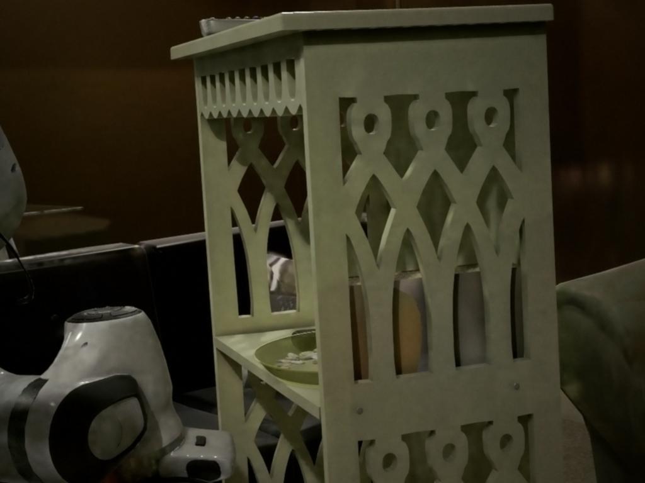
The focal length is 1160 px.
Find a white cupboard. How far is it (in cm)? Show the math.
Location: (471, 109)
Edges: (361, 10), (371, 479)
Apparent span = sqrt((371 - 361)^2 + (479 - 10)^2) = 469 px
Physical span: about 40.7 cm
Depth = focal length * physical span / apparent span = 1160 * 40.7 / 469 = 100.7 cm
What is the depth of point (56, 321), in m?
2.597
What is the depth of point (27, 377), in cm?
101.3
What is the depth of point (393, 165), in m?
1.384
